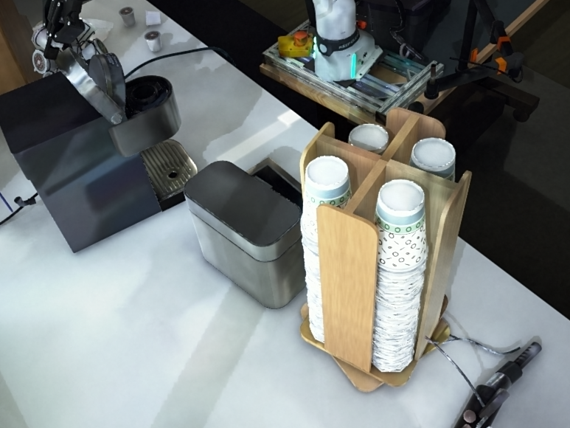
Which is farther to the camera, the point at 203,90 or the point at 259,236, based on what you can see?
the point at 203,90

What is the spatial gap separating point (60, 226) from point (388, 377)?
0.753 m

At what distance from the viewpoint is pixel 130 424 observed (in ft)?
3.703

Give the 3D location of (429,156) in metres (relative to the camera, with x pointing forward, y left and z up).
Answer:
(0.883, -0.207, 0.082)

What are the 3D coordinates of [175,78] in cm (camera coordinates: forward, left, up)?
(177.2, 31.9, 39.5)

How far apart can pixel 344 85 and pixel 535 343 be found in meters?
0.935

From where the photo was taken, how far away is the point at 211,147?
1.576 meters

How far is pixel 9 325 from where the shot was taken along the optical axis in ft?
4.214

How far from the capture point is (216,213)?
1146 millimetres

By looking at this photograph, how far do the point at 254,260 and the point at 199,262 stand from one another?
0.815 ft

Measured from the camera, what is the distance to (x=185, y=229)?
4.635 feet

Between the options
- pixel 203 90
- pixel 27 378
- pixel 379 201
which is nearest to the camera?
pixel 379 201

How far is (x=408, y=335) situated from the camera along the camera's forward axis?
103.5cm

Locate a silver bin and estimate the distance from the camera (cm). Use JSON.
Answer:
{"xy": [260, 257], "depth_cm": 111.7}

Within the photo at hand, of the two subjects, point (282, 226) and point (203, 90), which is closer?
point (282, 226)

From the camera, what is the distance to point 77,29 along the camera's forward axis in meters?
1.003

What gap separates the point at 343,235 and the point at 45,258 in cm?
83.4

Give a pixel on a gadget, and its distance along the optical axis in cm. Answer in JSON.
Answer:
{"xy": [491, 400], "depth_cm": 105.3}

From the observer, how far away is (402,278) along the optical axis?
89.4 centimetres
